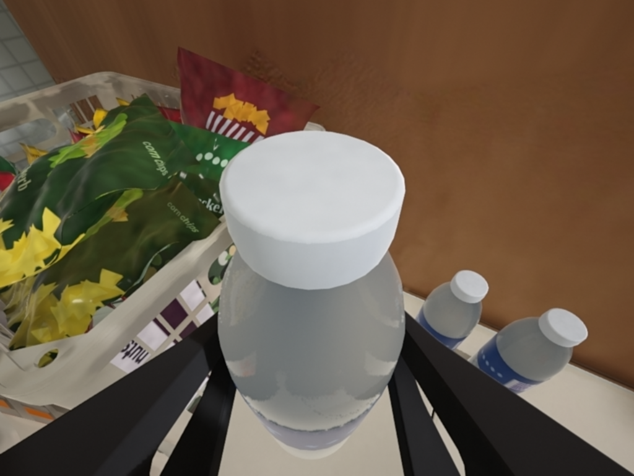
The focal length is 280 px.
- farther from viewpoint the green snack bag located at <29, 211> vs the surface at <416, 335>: the green snack bag located at <29, 211>
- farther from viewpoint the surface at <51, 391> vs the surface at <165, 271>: the surface at <165, 271>
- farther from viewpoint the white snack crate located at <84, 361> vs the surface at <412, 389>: the white snack crate located at <84, 361>
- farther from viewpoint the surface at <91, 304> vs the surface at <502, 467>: the surface at <91, 304>
